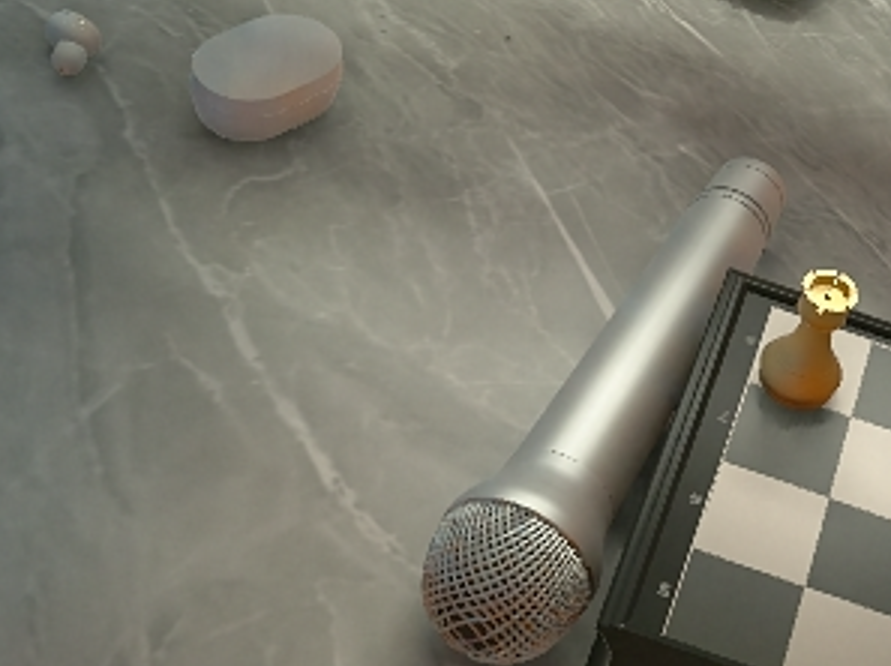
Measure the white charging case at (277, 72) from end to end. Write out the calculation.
Physical size ≈ 5.9 cm
Edges: (192, 101), (341, 52)
Apparent size = √((341 − 192)² + (101 − 52)²) = 157 px
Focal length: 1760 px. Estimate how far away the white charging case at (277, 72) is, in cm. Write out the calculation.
Depth = focal length × physical size ÷ apparent size = 1760 × 5.9 ÷ 157 = 66.1 cm
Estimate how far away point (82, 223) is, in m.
0.615
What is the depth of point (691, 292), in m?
0.602
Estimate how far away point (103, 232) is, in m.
0.614
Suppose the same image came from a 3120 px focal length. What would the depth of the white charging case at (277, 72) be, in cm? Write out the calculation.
Depth = focal length × physical size ÷ apparent size = 3120 × 5.9 ÷ 157 = 117.2 cm
